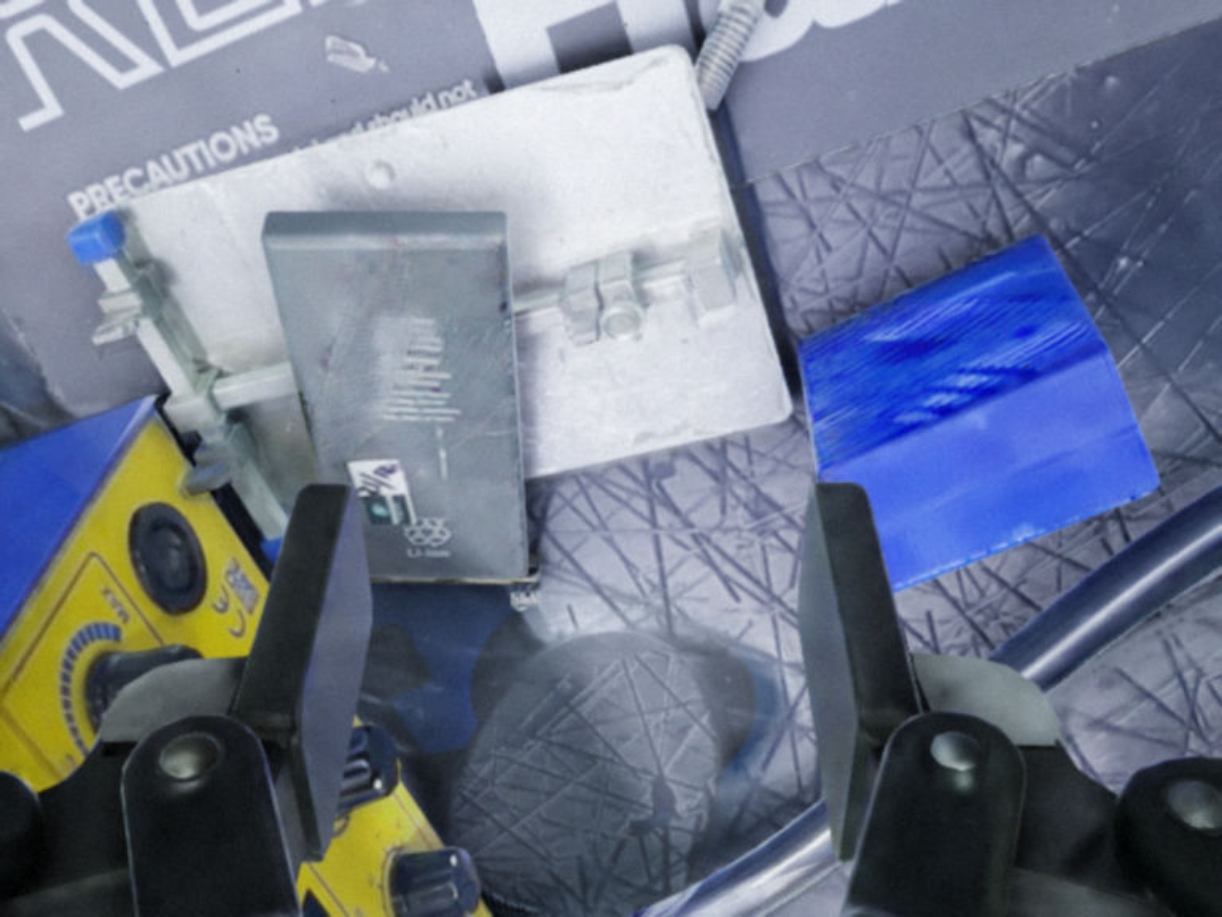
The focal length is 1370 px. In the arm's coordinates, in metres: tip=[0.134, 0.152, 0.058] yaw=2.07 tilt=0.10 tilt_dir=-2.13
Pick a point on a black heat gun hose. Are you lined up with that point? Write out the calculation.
Black heat gun hose: at (1079, 621)
Going straight down, the gripper lands at: (623, 215)
Offset right in the picture ≈ 0.091 m
Offset up in the picture ≈ -0.076 m
Picture right, in the arm's axes = (cos(yaw), sin(yaw)) = (cos(2.07), sin(2.07)) = (-0.479, 0.878)
Picture up, in the arm's axes = (-sin(yaw), cos(yaw)) = (-0.878, -0.479)
Move = offset right × picture right + offset up × picture up = 0.091 × (-0.479, 0.878) + (-0.076) × (-0.878, -0.479) = (0.023, 0.116) m
Goal = tip + move = (0.134, 0.152) + (0.023, 0.116) = (0.157, 0.268) m
Length of the move = √(0.023² + 0.116²) = 0.118 m
Lined up (within 0.02 m)? 0.118 ≥ 0.02, so no
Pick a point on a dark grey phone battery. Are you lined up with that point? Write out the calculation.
Dark grey phone battery: at (368, 368)
Going straight down, the gripper lands at: (623, 215)
Offset right in the picture ≈ -0.047 m
Offset up in the picture ≈ -0.023 m
Picture right, in the arm's axes = (cos(yaw), sin(yaw)) = (cos(2.07), sin(2.07)) = (-0.479, 0.878)
Picture up, in the arm's axes = (-sin(yaw), cos(yaw)) = (-0.878, -0.479)
Move = offset right × picture right + offset up × picture up = -0.047 × (-0.479, 0.878) + (-0.023) × (-0.878, -0.479) = (0.043, -0.030) m
Goal = tip + move = (0.134, 0.152) + (0.043, -0.030) = (0.177, 0.122) m
Length of the move = √(0.043² + (-0.030)²) = 0.052 m
Lined up (within 0.02 m)? 0.052 ≥ 0.02, so no
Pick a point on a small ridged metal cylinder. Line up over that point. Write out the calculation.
Small ridged metal cylinder: at (731, 16)
Going straight down, the gripper lands at: (623, 215)
Offset right in the picture ≈ 0.018 m
Offset up in the picture ≈ 0.036 m
Picture right, in the arm's axes = (cos(yaw), sin(yaw)) = (cos(2.07), sin(2.07)) = (-0.479, 0.878)
Picture up, in the arm's axes = (-sin(yaw), cos(yaw)) = (-0.878, -0.479)
Move = offset right × picture right + offset up × picture up = 0.018 × (-0.479, 0.878) + 0.036 × (-0.878, -0.479) = (-0.040, -0.001) m
Goal = tip + move = (0.134, 0.152) + (-0.040, -0.001) = (0.094, 0.151) m
Length of the move = √((-0.040)² + (-0.001)²) = 0.040 m
Lined up before moving (within 0.02 m)? 0.040 ≥ 0.02, so no
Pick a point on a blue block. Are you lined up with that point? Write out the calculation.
Blue block: at (972, 384)
Going straight down, the gripper lands at: (623, 215)
Offset right in the picture ≈ 0.058 m
Offset up in the picture ≈ -0.015 m
Picture right, in the arm's axes = (cos(yaw), sin(yaw)) = (cos(2.07), sin(2.07)) = (-0.479, 0.878)
Picture up, in the arm's axes = (-sin(yaw), cos(yaw)) = (-0.878, -0.479)
Move = offset right × picture right + offset up × picture up = 0.058 × (-0.479, 0.878) + (-0.015) × (-0.878, -0.479) = (-0.015, 0.058) m
Goal = tip + move = (0.134, 0.152) + (-0.015, 0.058) = (0.119, 0.210) m
Length of the move = √((-0.015)² + 0.058²) = 0.060 m
Lined up (within 0.02 m)? 0.060 ≥ 0.02, so no
